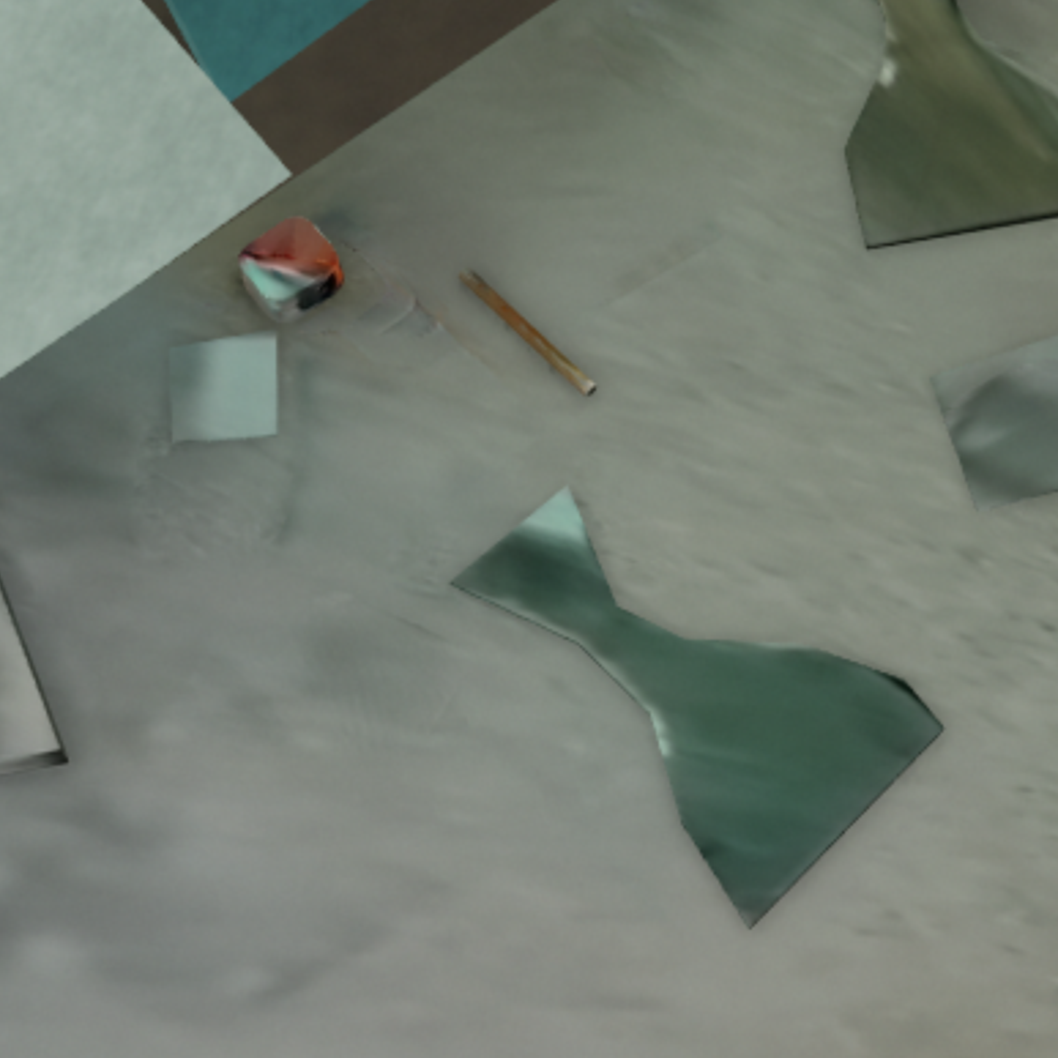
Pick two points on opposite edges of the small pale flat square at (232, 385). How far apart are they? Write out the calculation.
Real size ≈ 8.0 cm
Edge pixels: (170, 390), (275, 383)
Size in the image = √((275 - 170)² + (390 - 383)²) = 105 px
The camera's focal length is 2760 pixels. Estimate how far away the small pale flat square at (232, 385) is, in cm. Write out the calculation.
Depth = focal length · real size / size in the image = 2760 · 8.0 / 105 = 210.3 cm
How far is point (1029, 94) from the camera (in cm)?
203.2
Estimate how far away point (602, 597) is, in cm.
191.1
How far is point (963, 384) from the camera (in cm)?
193.1
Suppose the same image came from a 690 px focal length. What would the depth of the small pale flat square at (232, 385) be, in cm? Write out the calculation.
Depth = focal length · real size / size in the image = 690 · 8.0 / 105 = 52.6 cm
